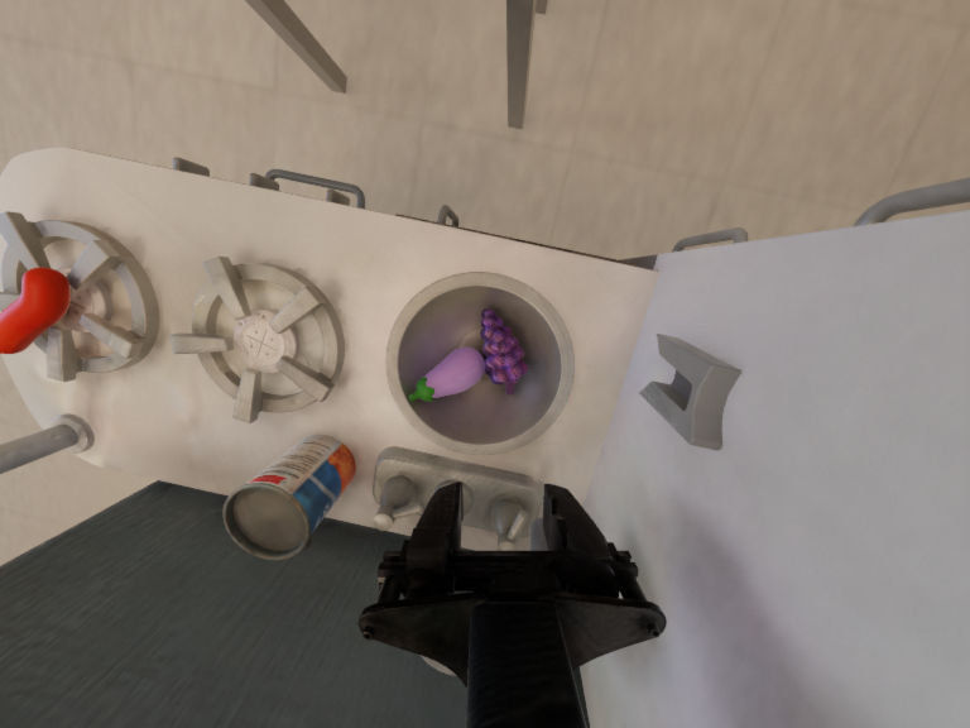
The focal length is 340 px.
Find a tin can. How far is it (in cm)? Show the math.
Pixel: (283, 506)
Edges: (269, 465), (315, 527)
Span in pixels = √((315 - 269)² + (527 - 465)²) = 77 px
True span ≈ 6.2 cm
Distance = focal length × true span / span in pixels = 340 × 6.2 / 77 = 27.4 cm
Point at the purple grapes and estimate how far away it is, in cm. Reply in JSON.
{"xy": [504, 357], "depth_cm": 30.5}
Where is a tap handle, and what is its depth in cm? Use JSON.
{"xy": [393, 488], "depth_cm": 28.8}
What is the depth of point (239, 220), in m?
0.275
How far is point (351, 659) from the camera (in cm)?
27.4
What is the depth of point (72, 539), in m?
0.325
